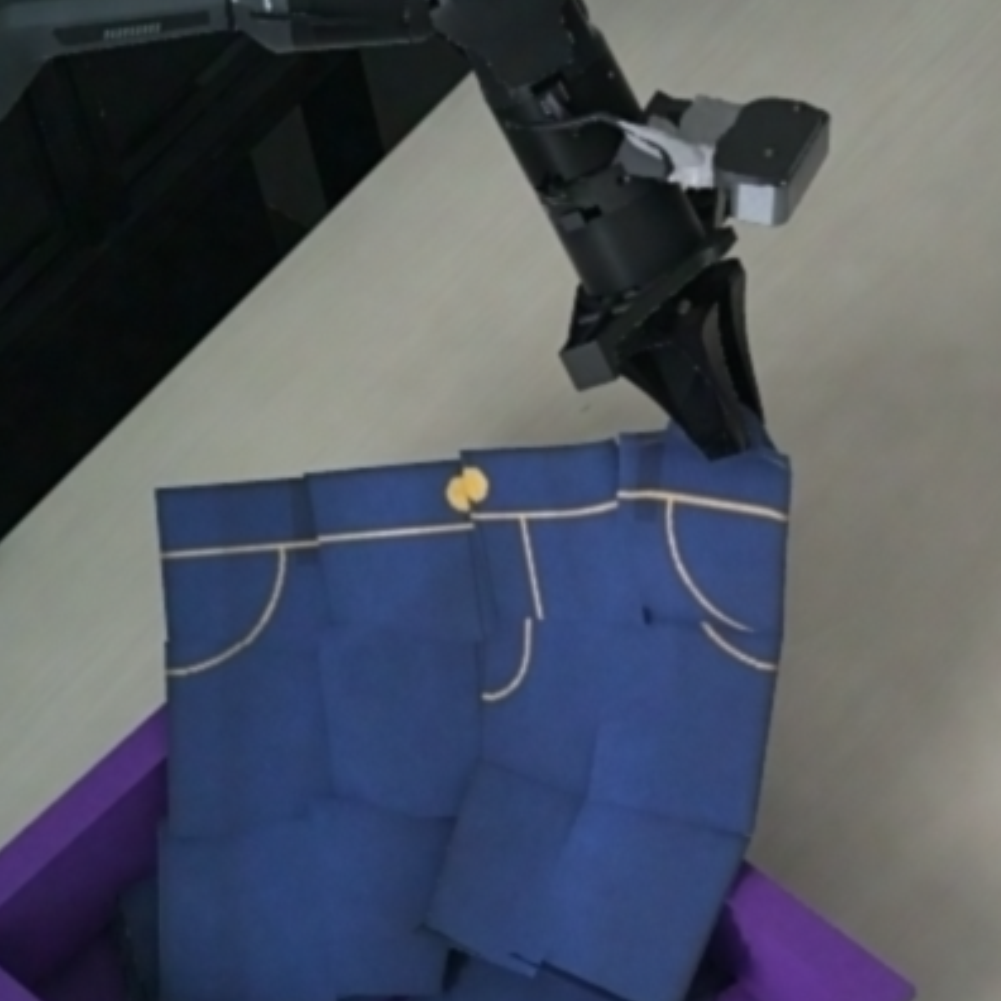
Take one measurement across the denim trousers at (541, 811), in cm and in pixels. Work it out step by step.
Actual size ≈ 27.4 cm
Endpoints: (167, 774), (753, 833)
Size in pixels = sqrt((753 - 167)^2 + (833 - 774)^2) = 589 px
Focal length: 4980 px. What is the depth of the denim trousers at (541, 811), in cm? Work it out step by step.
Distance = focal length * actual size / size in pixels = 4980 * 27.4 / 589 = 231.7 cm
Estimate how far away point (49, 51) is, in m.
2.057
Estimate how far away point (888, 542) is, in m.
2.388
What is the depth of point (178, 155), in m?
2.567
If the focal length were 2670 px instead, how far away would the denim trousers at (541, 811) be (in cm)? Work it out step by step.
Distance = focal length * actual size / size in pixels = 2670 * 27.4 / 589 = 124.2 cm
